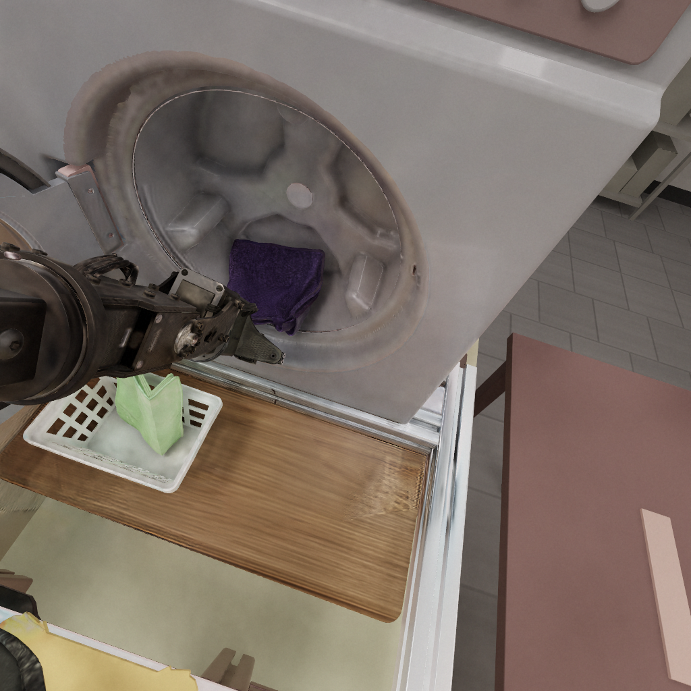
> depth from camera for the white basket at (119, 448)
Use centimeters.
Roughly 40.3 cm from the viewpoint.
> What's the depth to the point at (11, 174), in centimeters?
Maybe 23.6 cm.
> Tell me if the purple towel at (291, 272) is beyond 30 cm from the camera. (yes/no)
yes
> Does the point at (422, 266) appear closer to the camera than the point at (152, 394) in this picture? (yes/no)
yes
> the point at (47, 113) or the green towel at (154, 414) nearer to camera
The point at (47, 113) is nearer.
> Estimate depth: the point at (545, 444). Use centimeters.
It's about 64.1 cm away.
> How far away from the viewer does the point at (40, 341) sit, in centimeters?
10.9 cm.
